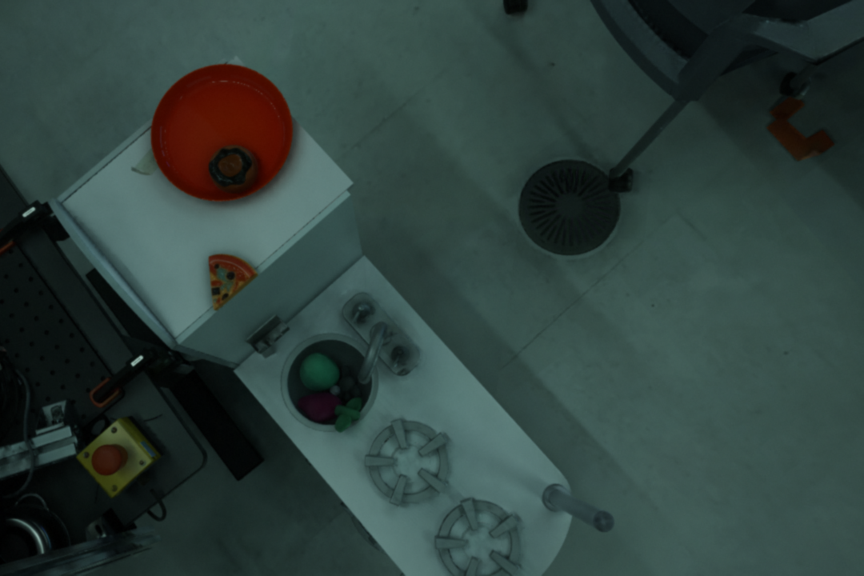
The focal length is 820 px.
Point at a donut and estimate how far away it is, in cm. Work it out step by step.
Position in the image: (240, 162)
Edge pixels: (209, 169), (258, 169)
Size in the image = 258 - 209 = 49 px
Actual size ≈ 6.2 cm
Distance = focal length · actual size / size in the image = 820 · 6.2 / 49 = 103.8 cm
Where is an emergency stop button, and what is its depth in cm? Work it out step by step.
Position in the image: (113, 472)
Edge pixels: (96, 481), (149, 436)
Size in the image = √((149 - 96)² + (481 - 436)²) = 70 px
Actual size ≈ 8.9 cm
Distance = focal length · actual size / size in the image = 820 · 8.9 / 70 = 104.3 cm
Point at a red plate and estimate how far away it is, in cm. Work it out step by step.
Position in the image: (226, 106)
Edge pixels: (157, 164), (285, 100)
Size in the image = √((285 - 157)² + (164 - 100)²) = 143 px
Actual size ≈ 18.2 cm
Distance = focal length · actual size / size in the image = 820 · 18.2 / 143 = 104.4 cm
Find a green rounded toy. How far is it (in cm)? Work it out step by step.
Position in the image: (314, 366)
Edge pixels: (304, 358), (332, 386)
Size in the image = √((332 - 304)² + (386 - 358)²) = 40 px
Actual size ≈ 6.6 cm
Distance = focal length · actual size / size in the image = 820 · 6.6 / 40 = 135.3 cm
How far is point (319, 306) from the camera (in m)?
1.393
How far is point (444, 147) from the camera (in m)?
1.888
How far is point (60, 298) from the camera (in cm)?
114.8
